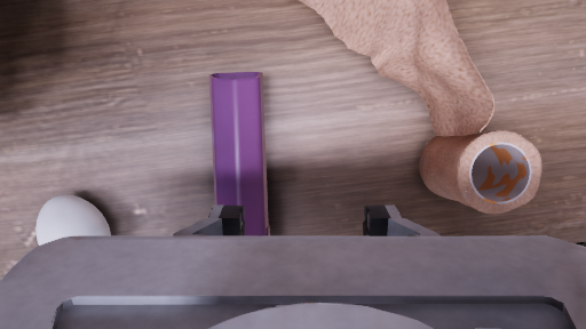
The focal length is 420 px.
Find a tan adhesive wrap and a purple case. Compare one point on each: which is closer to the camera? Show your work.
Tan adhesive wrap: pixel (449, 79), depth ≈ 26.0 cm
Purple case: pixel (243, 171), depth ≈ 28.9 cm
Compare the depths: 26.0 < 28.9
Closer: tan adhesive wrap
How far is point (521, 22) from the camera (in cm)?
30.9
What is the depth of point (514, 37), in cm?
31.0
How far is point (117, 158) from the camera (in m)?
0.317
